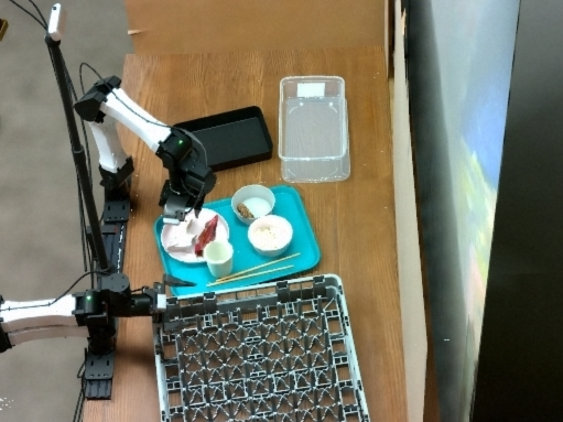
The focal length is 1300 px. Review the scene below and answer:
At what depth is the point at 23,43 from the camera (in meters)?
5.174

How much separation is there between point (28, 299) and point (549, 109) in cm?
289.1

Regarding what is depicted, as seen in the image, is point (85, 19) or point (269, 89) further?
point (85, 19)

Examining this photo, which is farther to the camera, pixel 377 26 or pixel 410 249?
pixel 377 26

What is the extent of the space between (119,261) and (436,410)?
949 mm

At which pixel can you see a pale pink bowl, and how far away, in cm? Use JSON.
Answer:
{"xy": [271, 222], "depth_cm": 355.7}

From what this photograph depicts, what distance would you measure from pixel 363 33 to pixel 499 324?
185.9 centimetres

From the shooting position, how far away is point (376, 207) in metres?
3.610

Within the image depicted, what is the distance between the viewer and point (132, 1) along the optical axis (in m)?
3.856

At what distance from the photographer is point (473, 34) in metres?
2.211

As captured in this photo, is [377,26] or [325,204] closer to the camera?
[325,204]

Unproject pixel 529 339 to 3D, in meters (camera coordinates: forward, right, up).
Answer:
(2.297, 0.439, -0.229)

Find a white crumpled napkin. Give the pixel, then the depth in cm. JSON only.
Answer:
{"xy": [177, 242], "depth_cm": 350.3}

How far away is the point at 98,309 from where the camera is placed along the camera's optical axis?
3.184 metres

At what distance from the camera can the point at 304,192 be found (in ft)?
12.004

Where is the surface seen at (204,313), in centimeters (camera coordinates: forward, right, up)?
(341.7, -20.1, -26.8)

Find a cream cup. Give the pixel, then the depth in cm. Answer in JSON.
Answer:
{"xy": [215, 258], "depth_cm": 349.9}

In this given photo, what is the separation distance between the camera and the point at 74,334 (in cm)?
325.0

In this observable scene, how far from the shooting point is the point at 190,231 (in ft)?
11.732

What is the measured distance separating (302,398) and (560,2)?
1.743m

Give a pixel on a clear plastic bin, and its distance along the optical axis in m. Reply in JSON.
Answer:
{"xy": [306, 120], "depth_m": 3.813}
